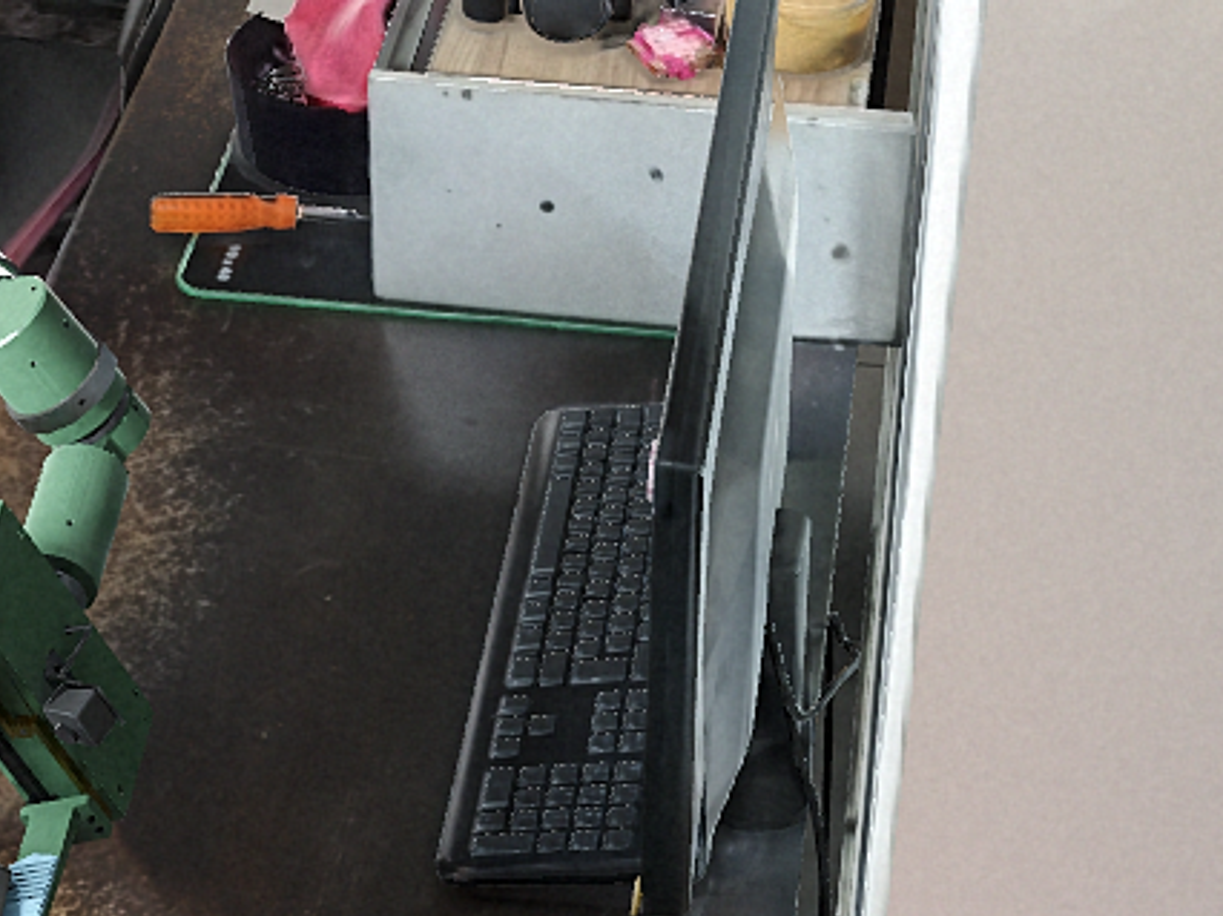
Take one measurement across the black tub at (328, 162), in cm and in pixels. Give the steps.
Physical size ≈ 15.0 cm
Edge pixels: (227, 52), (363, 198)
Size in pixels = √((363 - 227)² + (198 - 52)²) = 200 px
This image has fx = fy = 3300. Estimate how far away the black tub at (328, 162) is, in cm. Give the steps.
Depth = focal length × physical size / size in pixels = 3300 × 15.0 / 200 = 247.5 cm
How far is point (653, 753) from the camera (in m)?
1.683
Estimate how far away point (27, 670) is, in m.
1.535
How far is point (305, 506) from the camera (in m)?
2.156
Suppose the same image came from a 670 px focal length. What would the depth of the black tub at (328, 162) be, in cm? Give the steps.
Depth = focal length × physical size / size in pixels = 670 × 15.0 / 200 = 50.2 cm
